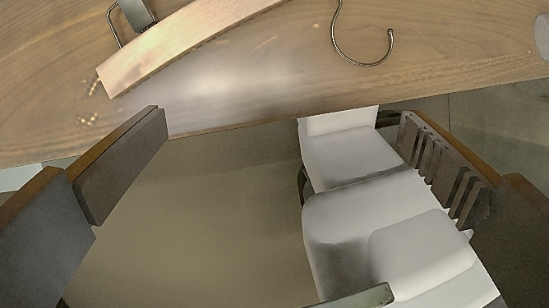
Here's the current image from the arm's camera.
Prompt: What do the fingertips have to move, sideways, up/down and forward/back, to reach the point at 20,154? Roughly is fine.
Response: Left 10 in, down 2 in, forward 2 in

